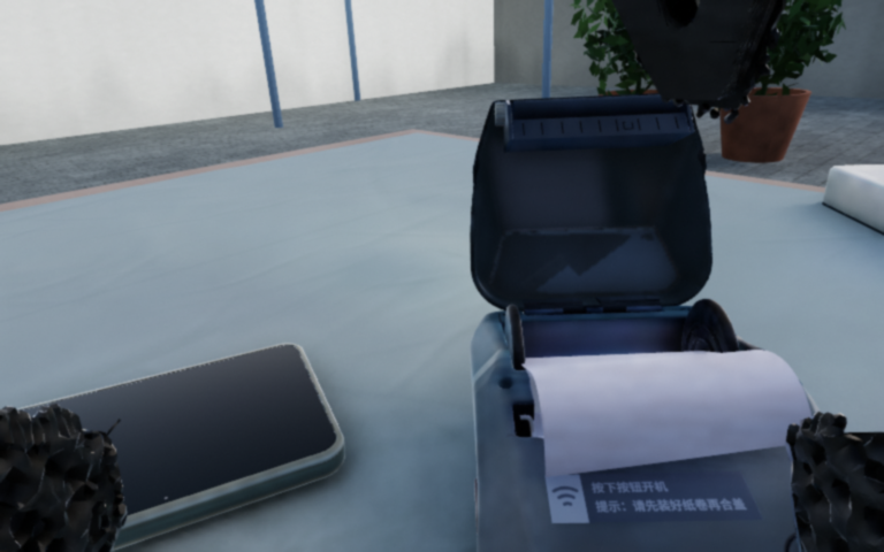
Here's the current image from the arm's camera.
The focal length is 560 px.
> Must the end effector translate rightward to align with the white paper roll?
Yes.
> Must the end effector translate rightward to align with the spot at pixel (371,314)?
No.
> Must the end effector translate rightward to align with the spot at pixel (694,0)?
Yes.
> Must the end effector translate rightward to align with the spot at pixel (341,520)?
No.
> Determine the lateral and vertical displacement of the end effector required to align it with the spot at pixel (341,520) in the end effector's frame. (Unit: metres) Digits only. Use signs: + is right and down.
-0.031, 0.053
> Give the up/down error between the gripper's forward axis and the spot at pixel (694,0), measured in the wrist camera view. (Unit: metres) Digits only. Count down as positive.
-0.073
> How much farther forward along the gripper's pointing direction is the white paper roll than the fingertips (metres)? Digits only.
0.047
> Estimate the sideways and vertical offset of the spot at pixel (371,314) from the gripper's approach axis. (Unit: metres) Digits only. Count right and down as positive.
-0.038, 0.013
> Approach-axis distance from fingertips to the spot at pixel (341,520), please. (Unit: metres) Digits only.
0.084
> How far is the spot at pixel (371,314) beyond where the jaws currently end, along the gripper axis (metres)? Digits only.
0.210
